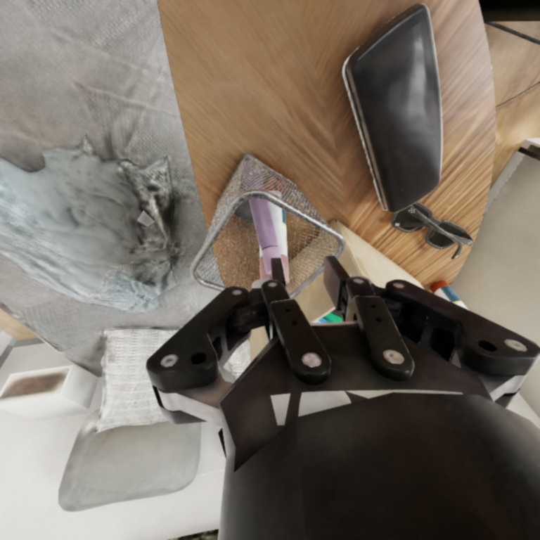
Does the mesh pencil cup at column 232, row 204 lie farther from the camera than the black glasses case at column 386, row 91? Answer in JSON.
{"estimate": false}
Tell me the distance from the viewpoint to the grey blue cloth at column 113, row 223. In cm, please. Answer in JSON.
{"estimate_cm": 69.6}
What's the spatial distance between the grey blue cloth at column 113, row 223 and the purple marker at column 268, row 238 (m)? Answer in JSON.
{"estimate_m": 0.670}
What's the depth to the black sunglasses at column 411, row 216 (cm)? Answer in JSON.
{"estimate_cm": 31.1}
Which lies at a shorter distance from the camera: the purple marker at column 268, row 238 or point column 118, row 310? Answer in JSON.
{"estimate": "purple marker at column 268, row 238"}
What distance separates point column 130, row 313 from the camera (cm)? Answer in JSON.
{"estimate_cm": 105.3}
